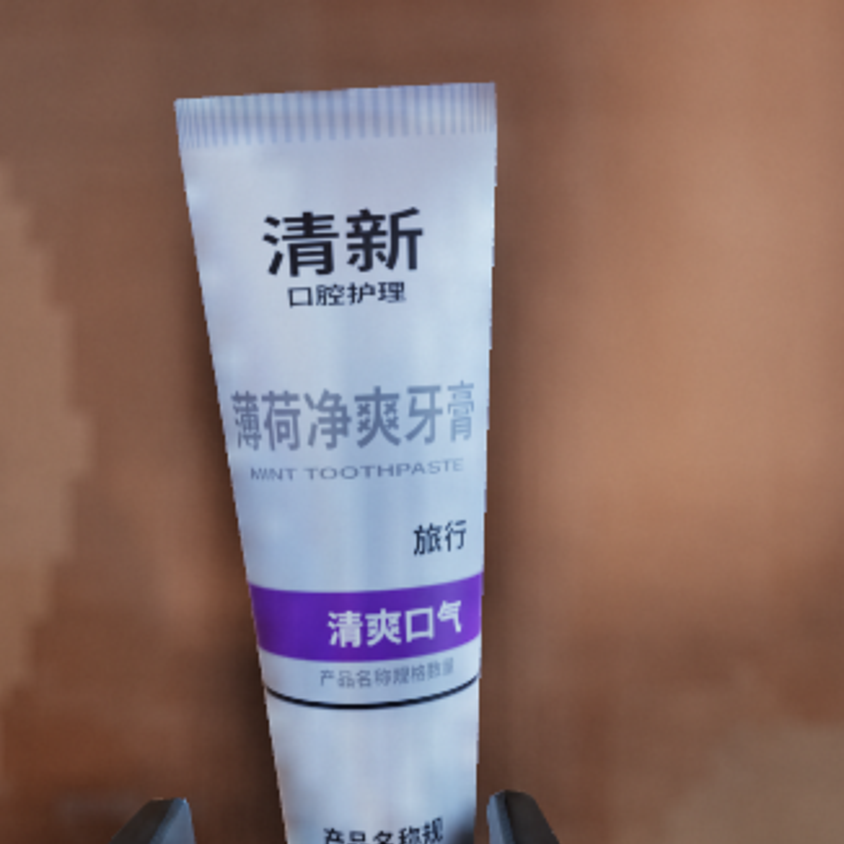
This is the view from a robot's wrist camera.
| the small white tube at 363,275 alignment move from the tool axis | right by 0.4 cm, then up by 6.8 cm |
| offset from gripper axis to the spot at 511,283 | right by 2.0 cm, then up by 6.6 cm |
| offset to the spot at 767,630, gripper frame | right by 5.7 cm, then up by 2.0 cm, then forward by 1.3 cm |
